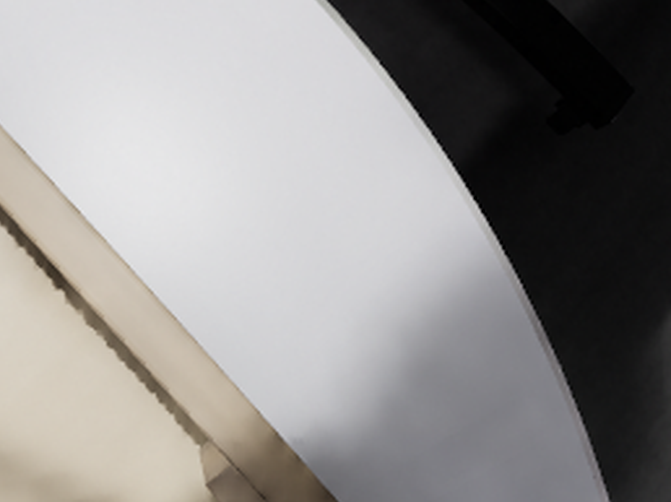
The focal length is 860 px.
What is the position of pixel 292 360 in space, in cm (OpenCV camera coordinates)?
(-0.9, 2.4, 18.7)

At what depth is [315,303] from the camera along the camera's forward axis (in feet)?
0.621

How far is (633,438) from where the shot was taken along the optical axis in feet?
3.273

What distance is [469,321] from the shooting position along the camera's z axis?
0.641ft

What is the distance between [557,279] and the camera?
0.998 metres

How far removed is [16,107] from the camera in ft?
0.598

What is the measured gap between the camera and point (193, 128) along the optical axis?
0.189m

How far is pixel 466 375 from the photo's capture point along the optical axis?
19.4 centimetres

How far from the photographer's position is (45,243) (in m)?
0.129

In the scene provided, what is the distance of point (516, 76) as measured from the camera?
39.99 inches

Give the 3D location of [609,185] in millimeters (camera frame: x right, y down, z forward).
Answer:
(336, -86, 1023)

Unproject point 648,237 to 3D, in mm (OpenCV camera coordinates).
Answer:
(388, -26, 1026)
